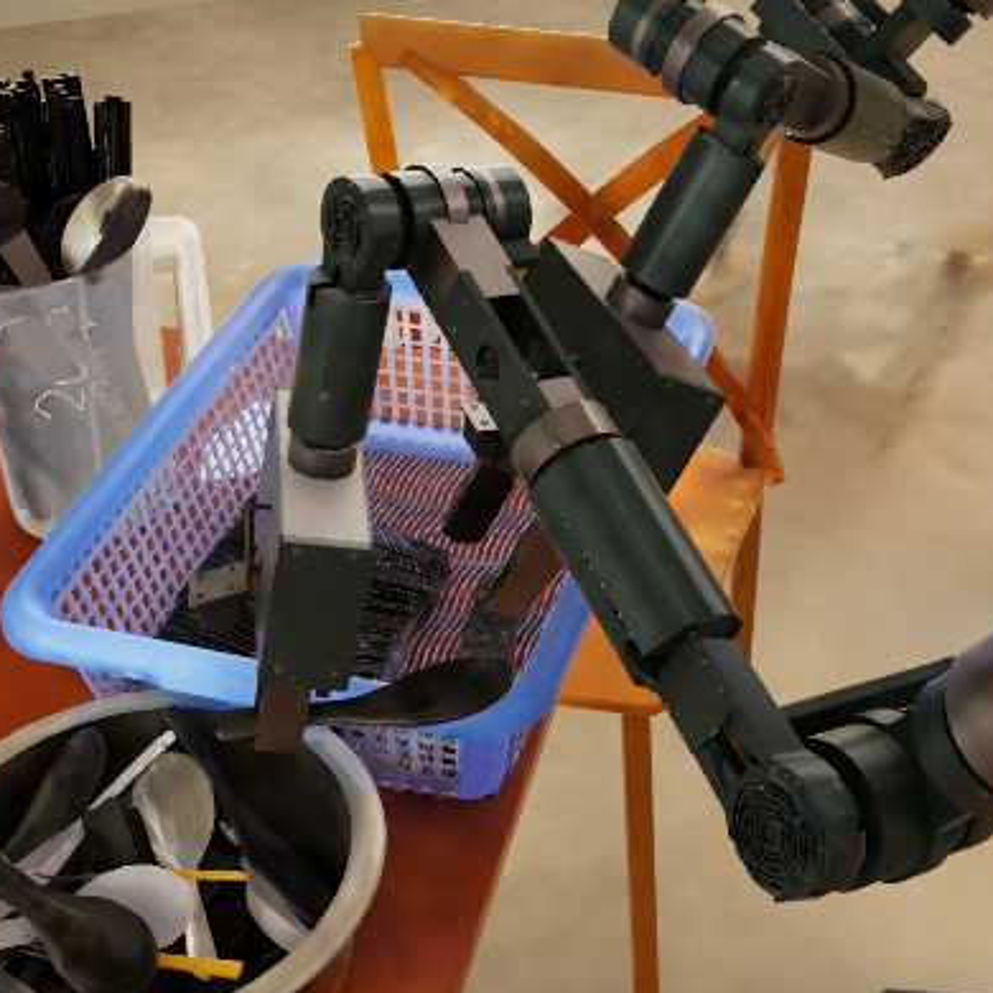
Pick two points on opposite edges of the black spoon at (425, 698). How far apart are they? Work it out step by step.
Physical size ≈ 9.5 cm
Edges: (340, 723), (513, 673)
Apparent size = √((513 - 340)² + (723 - 673)²) = 180 px
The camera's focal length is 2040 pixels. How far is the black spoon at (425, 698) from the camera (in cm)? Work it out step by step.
Depth = focal length × physical size / apparent size = 2040 × 9.5 / 180 = 107.7 cm
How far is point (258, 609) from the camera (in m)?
1.01
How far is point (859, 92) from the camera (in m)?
1.15
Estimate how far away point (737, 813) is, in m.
0.83
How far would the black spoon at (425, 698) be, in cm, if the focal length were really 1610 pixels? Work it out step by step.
Depth = focal length × physical size / apparent size = 1610 × 9.5 / 180 = 85.0 cm
